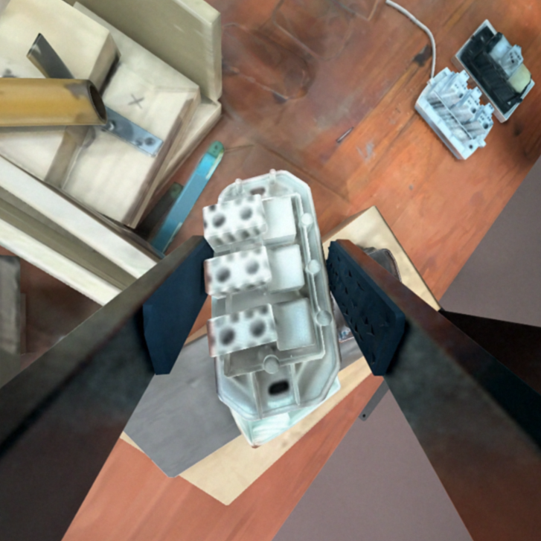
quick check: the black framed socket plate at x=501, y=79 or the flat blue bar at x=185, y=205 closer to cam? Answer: The flat blue bar
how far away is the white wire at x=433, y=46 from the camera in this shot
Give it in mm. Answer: About 311 mm
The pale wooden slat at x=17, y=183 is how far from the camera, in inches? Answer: About 6.1 in
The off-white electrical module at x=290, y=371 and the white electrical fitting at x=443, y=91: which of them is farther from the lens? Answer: The white electrical fitting
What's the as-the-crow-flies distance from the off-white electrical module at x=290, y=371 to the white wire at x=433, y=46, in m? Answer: About 0.469 m
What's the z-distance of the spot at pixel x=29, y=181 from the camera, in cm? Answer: About 15.7 cm
